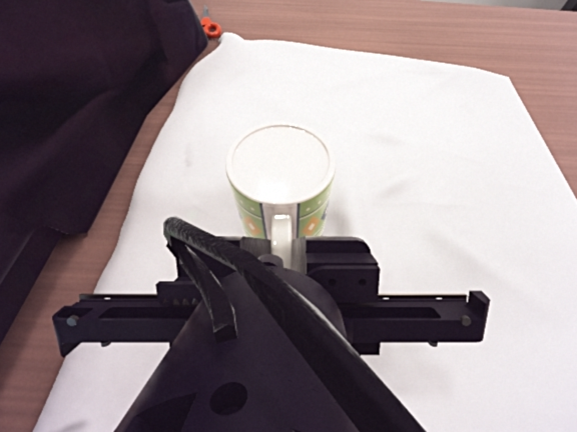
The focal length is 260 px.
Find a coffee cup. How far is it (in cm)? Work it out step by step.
Position in the image: (297, 193)
Endpoints: (229, 183), (328, 202)
Size in pixels = sqrt((328 - 229)^2 + (202 - 183)^2) = 101 px
Actual size ≈ 7.0 cm
Depth = focal length * actual size / size in pixels = 260 * 7.0 / 101 = 18.0 cm
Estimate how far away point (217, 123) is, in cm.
34.3
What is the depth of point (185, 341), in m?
0.062
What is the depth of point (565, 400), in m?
0.209
